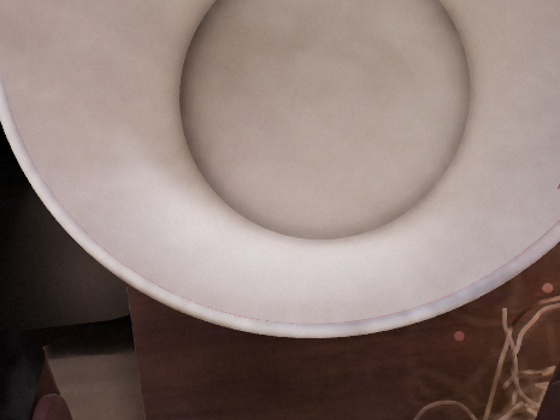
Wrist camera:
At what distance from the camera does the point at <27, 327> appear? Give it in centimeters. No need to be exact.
66 cm.
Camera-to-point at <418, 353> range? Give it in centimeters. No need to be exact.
28 cm.
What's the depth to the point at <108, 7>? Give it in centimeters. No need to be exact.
21 cm.
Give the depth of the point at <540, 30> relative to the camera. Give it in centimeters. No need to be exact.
20 cm.
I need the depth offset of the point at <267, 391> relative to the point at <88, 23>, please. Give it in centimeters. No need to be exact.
9 cm.
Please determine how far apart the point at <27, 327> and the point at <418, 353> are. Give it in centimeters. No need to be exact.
53 cm.
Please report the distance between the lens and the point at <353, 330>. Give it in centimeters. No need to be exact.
14 cm.
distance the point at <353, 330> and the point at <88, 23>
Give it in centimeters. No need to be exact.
13 cm.
